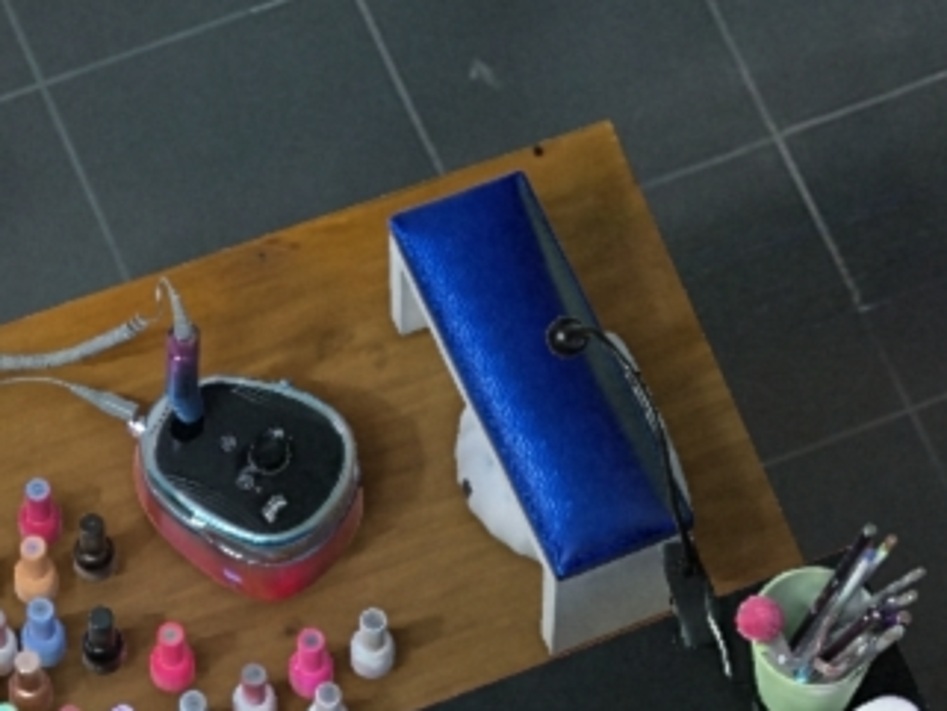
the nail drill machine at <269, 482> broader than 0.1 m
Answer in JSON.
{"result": true}
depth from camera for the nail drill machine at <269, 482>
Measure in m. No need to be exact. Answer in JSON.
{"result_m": 4.5}
